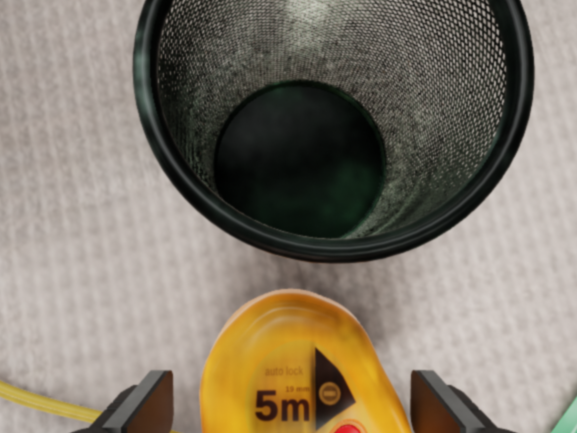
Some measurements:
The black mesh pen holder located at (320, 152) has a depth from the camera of 17 cm.
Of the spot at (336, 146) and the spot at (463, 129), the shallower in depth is the spot at (463, 129).
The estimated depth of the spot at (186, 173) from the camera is 7 cm.
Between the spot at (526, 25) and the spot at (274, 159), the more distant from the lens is the spot at (274, 159).
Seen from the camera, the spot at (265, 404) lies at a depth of 12 cm.
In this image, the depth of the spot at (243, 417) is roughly 12 cm.
